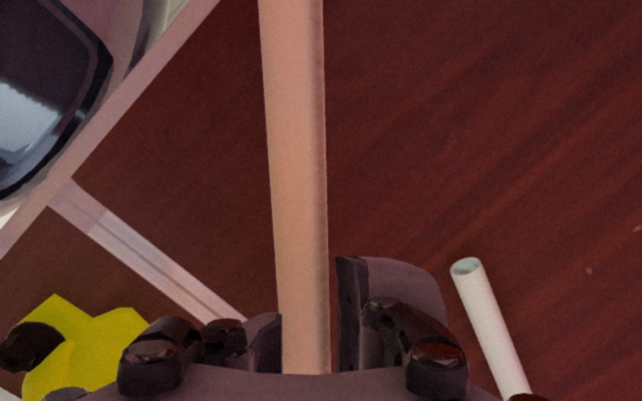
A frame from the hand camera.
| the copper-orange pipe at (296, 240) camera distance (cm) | 14 |
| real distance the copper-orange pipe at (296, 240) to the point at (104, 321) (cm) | 16 |
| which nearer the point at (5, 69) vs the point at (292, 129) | point at (292, 129) |
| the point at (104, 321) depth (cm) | 26 |
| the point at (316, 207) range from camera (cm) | 14 |
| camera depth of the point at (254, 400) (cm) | 7 |
